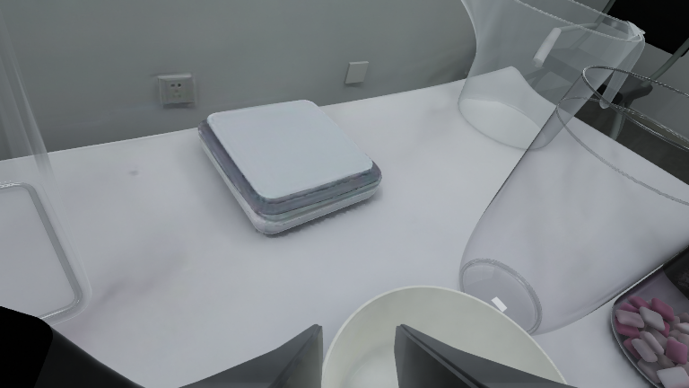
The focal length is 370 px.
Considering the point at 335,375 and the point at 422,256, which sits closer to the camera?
the point at 335,375

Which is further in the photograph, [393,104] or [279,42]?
[279,42]

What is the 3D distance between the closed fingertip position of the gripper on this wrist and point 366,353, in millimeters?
100

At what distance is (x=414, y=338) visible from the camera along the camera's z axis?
0.087m

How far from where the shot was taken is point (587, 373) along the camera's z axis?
0.769 ft

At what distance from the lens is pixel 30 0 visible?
0.740 metres

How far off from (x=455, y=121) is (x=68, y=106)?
0.951m

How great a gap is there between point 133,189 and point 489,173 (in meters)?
0.321

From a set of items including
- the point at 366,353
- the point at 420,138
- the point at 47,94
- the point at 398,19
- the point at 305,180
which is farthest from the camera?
the point at 398,19

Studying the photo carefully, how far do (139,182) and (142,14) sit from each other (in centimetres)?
81.3

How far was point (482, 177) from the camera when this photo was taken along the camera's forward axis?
0.370 metres

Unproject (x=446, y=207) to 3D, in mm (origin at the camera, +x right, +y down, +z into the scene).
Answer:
(89, 11, 322)

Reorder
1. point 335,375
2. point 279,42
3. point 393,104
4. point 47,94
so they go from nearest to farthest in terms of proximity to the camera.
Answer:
point 335,375
point 393,104
point 47,94
point 279,42

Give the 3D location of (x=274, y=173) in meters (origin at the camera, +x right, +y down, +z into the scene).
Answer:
(-0.050, -0.014, 0.259)

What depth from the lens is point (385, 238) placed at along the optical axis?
0.909 ft

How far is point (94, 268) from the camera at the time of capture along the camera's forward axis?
8.14 inches

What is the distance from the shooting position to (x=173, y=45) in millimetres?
958

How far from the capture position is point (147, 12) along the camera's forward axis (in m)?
0.873

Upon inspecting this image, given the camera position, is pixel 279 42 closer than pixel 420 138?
No

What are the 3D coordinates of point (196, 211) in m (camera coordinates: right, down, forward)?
(-0.102, 0.012, 0.252)

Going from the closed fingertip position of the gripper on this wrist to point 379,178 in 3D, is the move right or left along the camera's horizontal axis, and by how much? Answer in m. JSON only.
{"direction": "right", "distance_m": 0.024}

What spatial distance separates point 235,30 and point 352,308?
3.307 feet

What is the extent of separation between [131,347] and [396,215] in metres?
0.198

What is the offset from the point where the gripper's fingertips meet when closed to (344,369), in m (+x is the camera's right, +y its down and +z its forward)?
(-0.005, 0.045, 0.074)

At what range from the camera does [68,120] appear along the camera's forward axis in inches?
36.66

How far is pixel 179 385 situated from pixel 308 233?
0.120 m

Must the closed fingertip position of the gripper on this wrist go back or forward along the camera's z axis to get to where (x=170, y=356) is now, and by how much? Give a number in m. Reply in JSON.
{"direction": "forward", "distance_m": 0.072}
